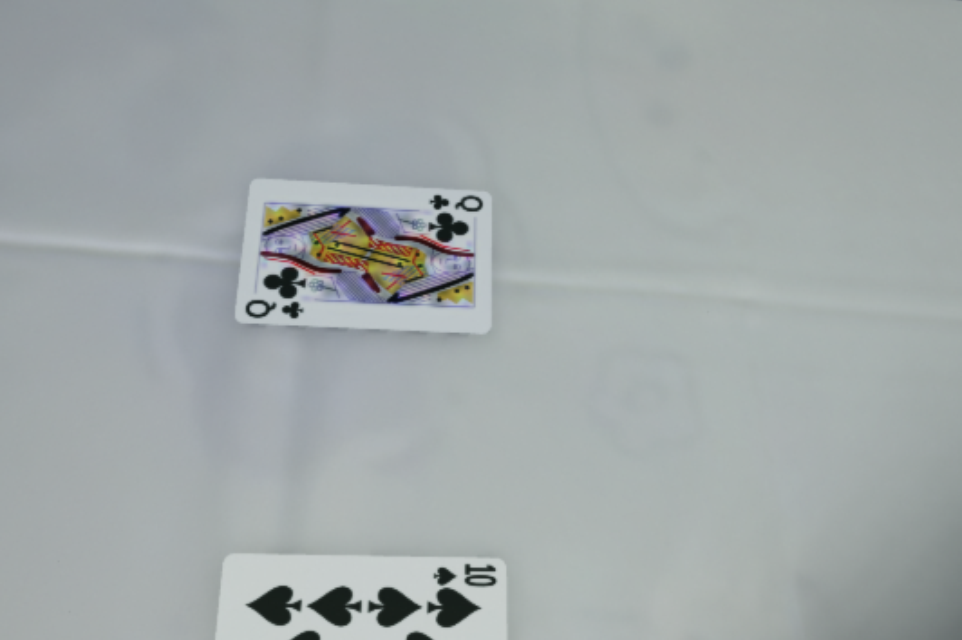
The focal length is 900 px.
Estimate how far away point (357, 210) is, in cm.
32.0
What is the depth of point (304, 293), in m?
0.307
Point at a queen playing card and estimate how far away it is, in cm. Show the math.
Location: (324, 250)
Opposite edges: (242, 250), (491, 262)
Size in the image = sqrt((491 - 242)^2 + (262 - 250)^2) = 249 px
True size ≈ 8.6 cm
Distance = focal length * true size / size in the image = 900 * 8.6 / 249 = 31.1 cm
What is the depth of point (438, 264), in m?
0.315
